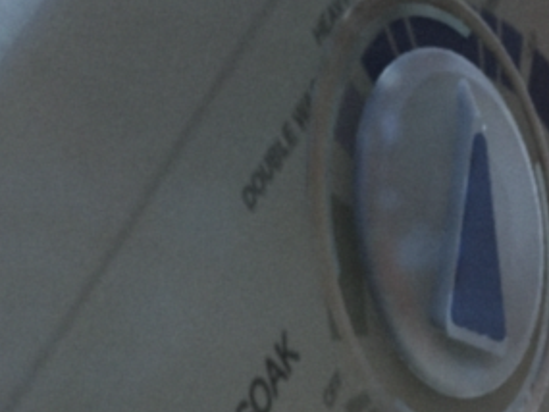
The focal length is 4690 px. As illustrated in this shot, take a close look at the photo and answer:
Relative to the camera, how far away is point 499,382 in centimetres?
69.4

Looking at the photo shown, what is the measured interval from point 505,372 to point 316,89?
0.189 feet

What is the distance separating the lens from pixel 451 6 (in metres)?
0.700

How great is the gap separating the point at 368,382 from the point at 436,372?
0.050 ft

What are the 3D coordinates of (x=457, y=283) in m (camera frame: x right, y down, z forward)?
(0.026, 0.011, 0.676)

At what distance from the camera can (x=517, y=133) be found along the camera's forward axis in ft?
2.317

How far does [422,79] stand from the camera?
68.4 centimetres

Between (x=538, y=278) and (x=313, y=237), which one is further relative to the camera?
(x=538, y=278)

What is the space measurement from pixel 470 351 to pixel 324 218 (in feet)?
0.121

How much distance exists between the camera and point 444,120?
0.686 meters

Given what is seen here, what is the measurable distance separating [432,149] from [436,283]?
2.0 cm

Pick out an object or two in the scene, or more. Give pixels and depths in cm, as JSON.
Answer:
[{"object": "washer dial", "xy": [455, 239], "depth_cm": 67.9}]

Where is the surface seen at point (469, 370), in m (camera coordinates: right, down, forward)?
(0.028, 0.024, 0.685)

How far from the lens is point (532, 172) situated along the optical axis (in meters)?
0.710

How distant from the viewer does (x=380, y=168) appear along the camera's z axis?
671 mm

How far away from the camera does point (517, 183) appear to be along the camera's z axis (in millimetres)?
702
